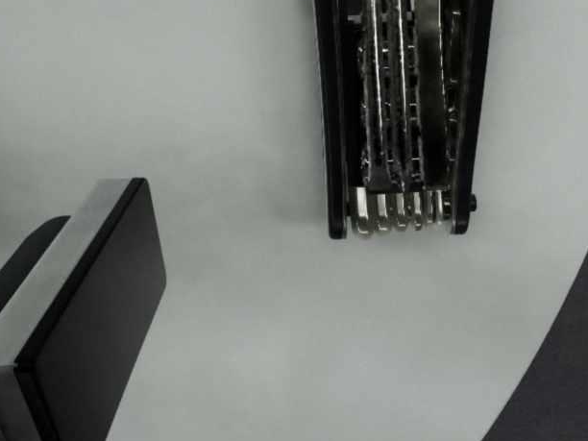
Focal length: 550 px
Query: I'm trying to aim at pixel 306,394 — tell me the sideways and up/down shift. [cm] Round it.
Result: Left 2 cm, down 14 cm.
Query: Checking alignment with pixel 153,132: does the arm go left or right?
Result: Left.
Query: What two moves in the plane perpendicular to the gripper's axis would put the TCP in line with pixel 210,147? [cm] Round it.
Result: Left 5 cm, down 3 cm.
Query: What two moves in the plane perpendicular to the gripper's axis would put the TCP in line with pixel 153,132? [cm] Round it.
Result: Left 6 cm, down 2 cm.
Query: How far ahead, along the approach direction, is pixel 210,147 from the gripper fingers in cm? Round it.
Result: About 8 cm.
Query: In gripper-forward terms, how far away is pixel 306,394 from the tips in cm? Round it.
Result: About 7 cm.
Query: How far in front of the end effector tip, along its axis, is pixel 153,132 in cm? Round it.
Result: About 8 cm.
